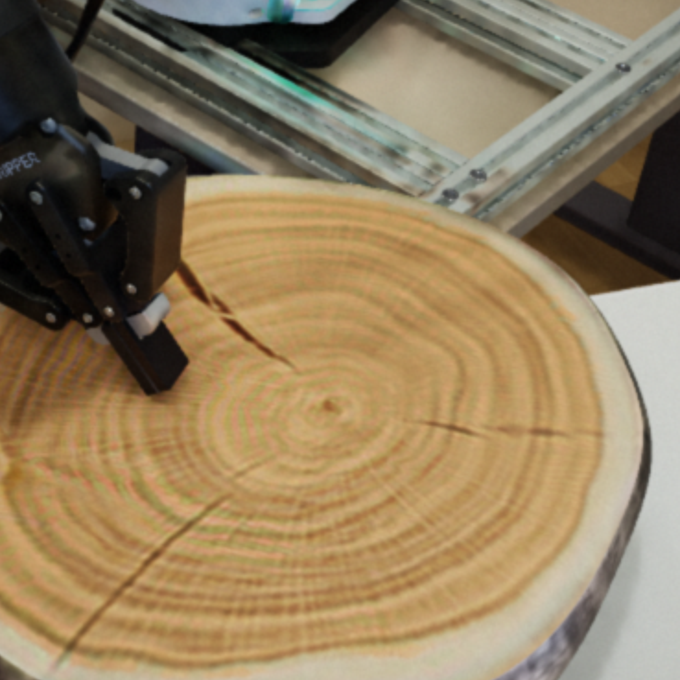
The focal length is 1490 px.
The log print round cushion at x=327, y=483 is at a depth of 61.7 centimeters.
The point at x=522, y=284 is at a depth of 71.9 centimeters.
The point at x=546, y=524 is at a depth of 60.8 centimeters.
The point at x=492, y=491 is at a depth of 61.9 centimeters.
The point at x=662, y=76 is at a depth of 97.7 centimeters.
